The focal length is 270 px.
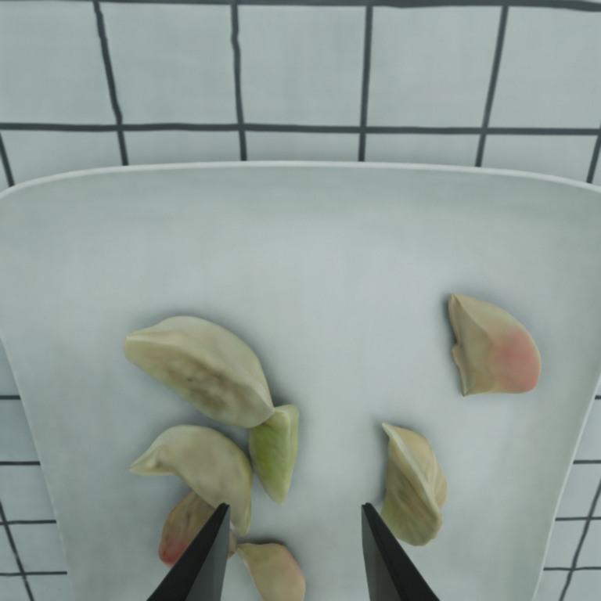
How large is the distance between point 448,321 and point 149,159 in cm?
14.1

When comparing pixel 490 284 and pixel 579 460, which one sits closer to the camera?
pixel 490 284

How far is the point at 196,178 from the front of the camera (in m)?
0.09

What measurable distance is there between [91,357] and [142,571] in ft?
0.41

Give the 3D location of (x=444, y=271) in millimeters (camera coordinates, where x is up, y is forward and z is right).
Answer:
(12, 111, 60)

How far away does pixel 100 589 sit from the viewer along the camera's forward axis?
13.6 centimetres

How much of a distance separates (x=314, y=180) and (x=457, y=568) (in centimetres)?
21.2

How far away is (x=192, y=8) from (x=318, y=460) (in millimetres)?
191

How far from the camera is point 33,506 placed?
5.80 inches

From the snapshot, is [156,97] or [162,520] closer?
[156,97]

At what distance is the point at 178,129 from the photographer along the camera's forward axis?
0.10 m

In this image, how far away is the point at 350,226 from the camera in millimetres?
106

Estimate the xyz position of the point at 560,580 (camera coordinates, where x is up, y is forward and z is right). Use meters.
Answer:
(-0.172, 0.165, 0.160)

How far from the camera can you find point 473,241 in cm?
10.4

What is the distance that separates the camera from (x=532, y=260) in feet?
0.34

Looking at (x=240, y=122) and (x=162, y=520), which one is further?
(x=162, y=520)

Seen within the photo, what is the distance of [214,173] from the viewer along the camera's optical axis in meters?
0.09
